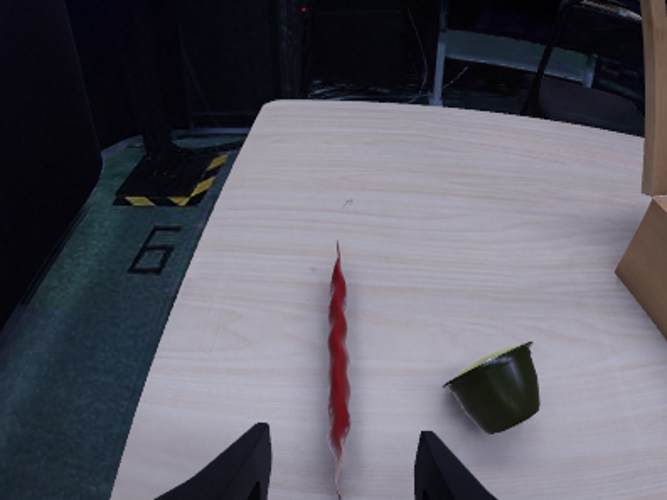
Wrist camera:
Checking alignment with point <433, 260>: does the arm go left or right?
Right
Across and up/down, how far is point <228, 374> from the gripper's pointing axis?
Left by 0.071 m, down by 0.067 m
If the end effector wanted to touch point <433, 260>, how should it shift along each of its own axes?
Right by 0.056 m, down by 0.031 m, forward by 0.216 m
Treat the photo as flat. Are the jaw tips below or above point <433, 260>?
Below
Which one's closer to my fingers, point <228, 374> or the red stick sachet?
The red stick sachet
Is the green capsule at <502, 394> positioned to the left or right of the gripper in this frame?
Right
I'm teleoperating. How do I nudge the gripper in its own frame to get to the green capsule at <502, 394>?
Right by 0.072 m, down by 0.047 m, forward by 0.080 m
